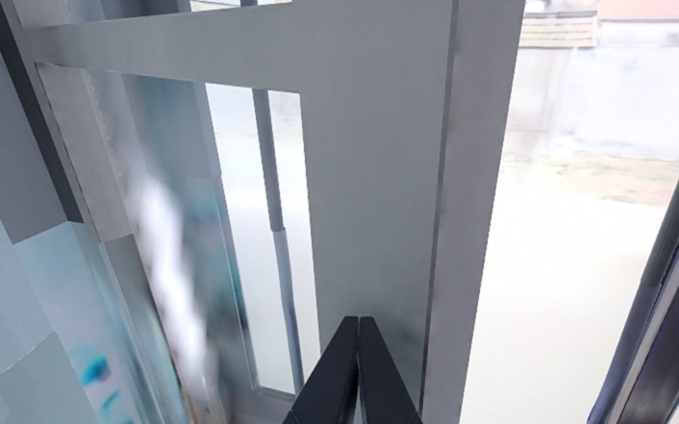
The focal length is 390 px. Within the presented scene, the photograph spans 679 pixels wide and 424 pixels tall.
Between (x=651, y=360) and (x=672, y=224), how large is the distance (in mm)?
210

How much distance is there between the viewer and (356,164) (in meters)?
0.104

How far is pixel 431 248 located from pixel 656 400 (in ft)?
1.582

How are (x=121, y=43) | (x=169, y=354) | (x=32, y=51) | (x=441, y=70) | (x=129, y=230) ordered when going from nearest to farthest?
(x=441, y=70), (x=121, y=43), (x=32, y=51), (x=129, y=230), (x=169, y=354)

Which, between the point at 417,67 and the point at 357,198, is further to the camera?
the point at 357,198

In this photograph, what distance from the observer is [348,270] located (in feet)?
0.396

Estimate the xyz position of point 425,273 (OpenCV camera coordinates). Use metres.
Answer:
(0.023, 0.016, 0.098)

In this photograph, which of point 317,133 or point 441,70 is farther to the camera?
point 317,133

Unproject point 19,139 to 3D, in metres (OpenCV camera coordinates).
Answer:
(-0.277, -0.061, 0.377)

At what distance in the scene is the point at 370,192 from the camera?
10.3cm

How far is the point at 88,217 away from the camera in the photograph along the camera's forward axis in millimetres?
367

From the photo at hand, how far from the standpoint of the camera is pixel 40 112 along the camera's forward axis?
1.223ft

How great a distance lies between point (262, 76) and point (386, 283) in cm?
7.1

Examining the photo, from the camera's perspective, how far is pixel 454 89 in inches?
3.14

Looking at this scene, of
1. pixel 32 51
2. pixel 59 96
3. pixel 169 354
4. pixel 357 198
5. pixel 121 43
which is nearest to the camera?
pixel 357 198

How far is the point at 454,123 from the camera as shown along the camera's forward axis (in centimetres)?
8.3

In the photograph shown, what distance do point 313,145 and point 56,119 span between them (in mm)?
302

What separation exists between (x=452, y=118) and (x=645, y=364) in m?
0.454

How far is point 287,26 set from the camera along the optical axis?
10.7 cm

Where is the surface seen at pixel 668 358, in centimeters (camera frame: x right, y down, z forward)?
(34.1, 15.0, 36.4)

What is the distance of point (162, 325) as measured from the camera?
43.3 cm

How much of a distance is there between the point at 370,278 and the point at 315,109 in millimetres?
50
